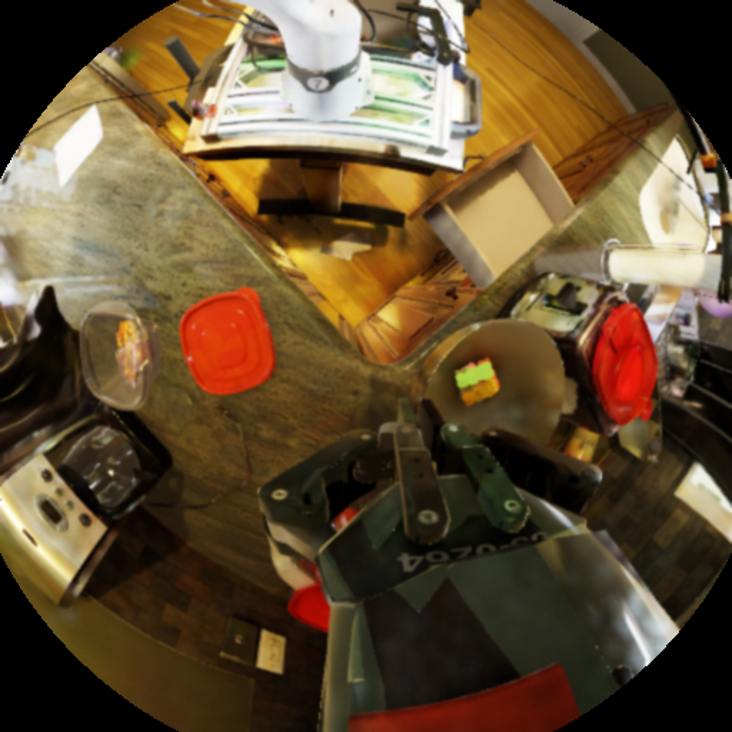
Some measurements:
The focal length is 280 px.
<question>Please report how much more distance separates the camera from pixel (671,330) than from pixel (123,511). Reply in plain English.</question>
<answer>Close to 0.185 metres.</answer>
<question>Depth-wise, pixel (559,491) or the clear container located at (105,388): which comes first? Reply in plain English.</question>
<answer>Pixel (559,491) is nearer.</answer>
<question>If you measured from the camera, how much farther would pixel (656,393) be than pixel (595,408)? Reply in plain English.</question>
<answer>My estimate is 0.049 metres.</answer>
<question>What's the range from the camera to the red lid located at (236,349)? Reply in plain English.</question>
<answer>Its depth is about 0.405 metres.</answer>
